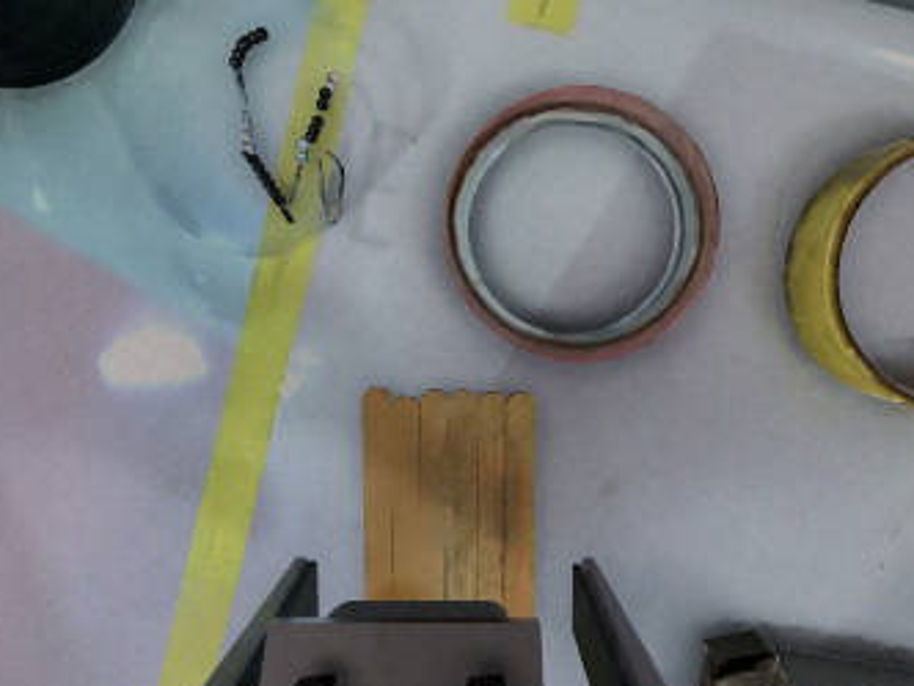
- how wide the red tape roll at pixel (576,106) is?
- 8.5 centimetres.
- Depth reading at the popsicle stick panel?
- 15.6 centimetres.
- how far away is the red tape roll at pixel (576,106) from the camera in this shot
- 13.9 centimetres.
